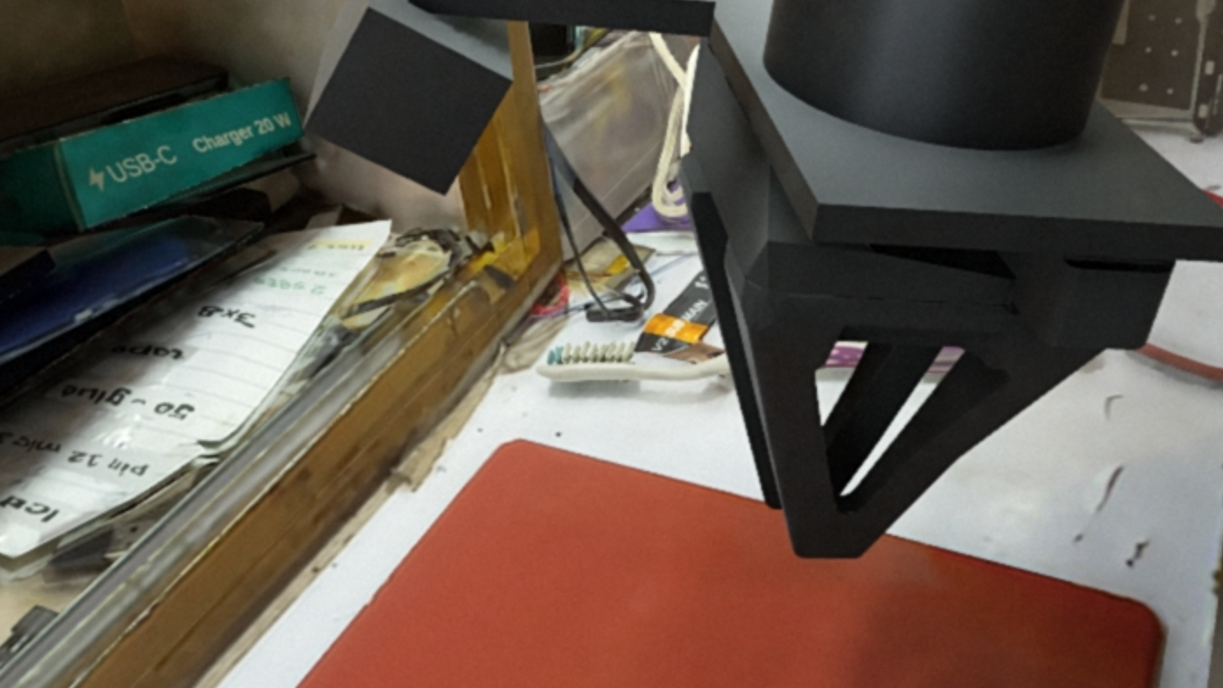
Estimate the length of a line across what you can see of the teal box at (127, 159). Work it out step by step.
Actual size ≈ 3.0 cm
Endpoints: (117, 123), (141, 209)
Apparent size = sqrt((141 - 117)^2 + (209 - 123)^2) = 89 px
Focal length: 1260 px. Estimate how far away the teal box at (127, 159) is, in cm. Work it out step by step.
Depth = focal length * actual size / apparent size = 1260 * 3.0 / 89 = 42.5 cm
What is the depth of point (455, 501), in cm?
38.2
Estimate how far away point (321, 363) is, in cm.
40.9
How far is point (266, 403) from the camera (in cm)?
39.2
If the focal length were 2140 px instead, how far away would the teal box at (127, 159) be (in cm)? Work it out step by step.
Depth = focal length * actual size / apparent size = 2140 * 3.0 / 89 = 72.1 cm
